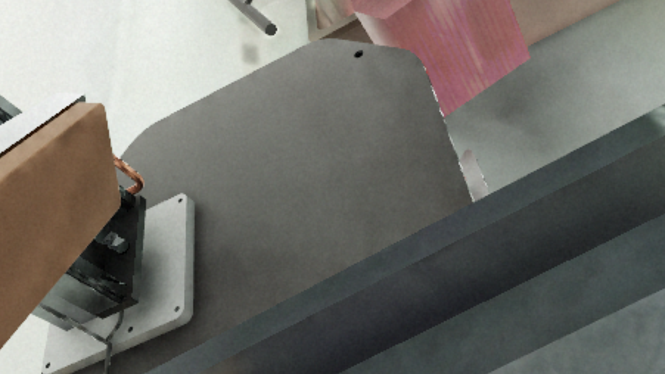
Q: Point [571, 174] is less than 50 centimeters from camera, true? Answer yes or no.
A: yes
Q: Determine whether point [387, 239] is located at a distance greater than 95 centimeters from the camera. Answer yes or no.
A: no
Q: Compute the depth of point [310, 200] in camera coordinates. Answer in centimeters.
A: I'd say 70.6 centimeters.
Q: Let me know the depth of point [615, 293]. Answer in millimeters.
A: Somewhere near 227 millimeters.
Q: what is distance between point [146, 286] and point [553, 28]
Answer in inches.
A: That's roughly 31.0 inches.
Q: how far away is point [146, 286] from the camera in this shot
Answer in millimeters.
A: 734 millimeters.
